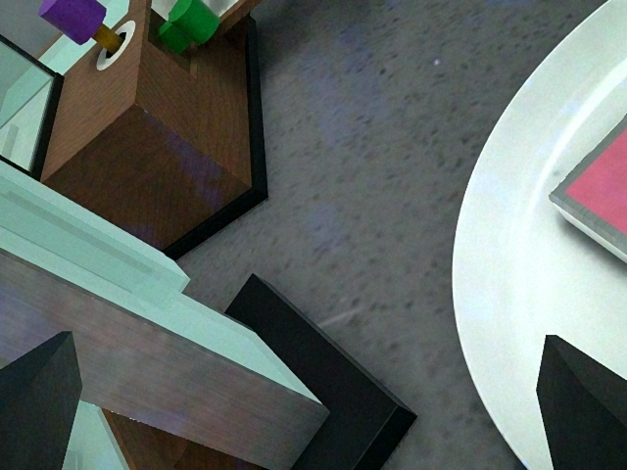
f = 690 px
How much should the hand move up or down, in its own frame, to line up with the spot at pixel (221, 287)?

107 millimetres down

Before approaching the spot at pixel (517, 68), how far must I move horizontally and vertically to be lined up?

80 millimetres to the right, 0 millimetres up

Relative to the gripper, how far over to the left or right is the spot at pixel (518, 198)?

69 millimetres to the right

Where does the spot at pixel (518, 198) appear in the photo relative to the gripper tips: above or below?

above

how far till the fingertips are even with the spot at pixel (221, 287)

199 millimetres

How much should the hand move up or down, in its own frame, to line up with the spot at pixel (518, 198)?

29 millimetres down

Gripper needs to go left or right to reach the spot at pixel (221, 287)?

left

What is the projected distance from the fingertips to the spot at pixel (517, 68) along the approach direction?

185 millimetres

